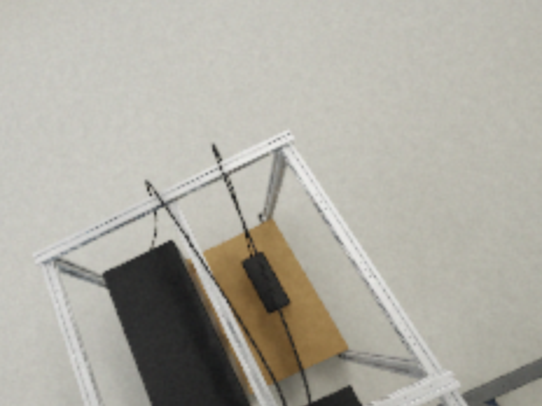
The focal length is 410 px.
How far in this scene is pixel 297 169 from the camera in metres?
0.68

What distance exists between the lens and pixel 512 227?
1.27 m

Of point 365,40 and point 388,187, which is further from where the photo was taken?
point 365,40

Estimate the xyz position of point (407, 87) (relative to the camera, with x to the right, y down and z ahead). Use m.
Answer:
(0.363, -0.354, 1.375)

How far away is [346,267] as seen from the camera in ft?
3.93

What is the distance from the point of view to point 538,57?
143.1cm

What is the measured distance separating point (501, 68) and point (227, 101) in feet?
2.55

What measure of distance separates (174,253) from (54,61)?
1019 millimetres

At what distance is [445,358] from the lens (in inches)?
45.55

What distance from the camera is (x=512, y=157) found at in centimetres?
132.9

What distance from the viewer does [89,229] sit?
60.1 cm

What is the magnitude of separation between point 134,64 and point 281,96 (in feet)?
1.71

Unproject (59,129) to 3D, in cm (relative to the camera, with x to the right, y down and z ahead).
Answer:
(-73.1, -25.8, 124.2)

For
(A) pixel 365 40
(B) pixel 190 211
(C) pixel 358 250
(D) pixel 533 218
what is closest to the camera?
(C) pixel 358 250

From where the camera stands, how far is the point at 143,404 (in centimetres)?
103.9

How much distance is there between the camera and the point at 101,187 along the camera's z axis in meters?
1.20

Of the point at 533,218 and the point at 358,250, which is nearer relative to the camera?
the point at 358,250

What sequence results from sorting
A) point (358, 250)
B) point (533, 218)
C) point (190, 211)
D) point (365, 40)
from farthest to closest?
1. point (365, 40)
2. point (533, 218)
3. point (190, 211)
4. point (358, 250)

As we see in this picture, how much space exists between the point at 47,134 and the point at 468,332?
51.83 inches

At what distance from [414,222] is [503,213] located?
21.0 cm

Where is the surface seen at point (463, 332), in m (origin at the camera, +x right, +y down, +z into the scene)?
(0.417, 0.303, 1.179)

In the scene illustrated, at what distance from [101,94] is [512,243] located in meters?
1.25
